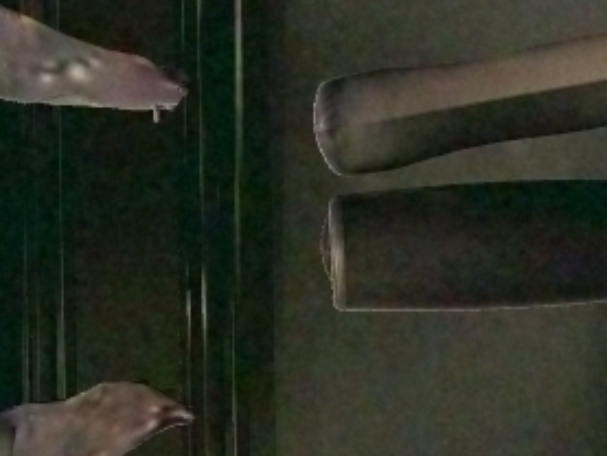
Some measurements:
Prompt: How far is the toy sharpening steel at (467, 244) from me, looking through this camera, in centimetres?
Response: Approximately 16.5 cm.

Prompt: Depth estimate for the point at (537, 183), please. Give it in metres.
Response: Approximately 0.170 m.

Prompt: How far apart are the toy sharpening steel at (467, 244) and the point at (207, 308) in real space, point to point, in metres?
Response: Approximately 0.369 m.

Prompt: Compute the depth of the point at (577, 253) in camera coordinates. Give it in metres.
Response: Approximately 0.165 m.

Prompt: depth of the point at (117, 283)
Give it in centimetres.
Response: Approximately 63.5 cm.

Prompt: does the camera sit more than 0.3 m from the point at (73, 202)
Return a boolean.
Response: True

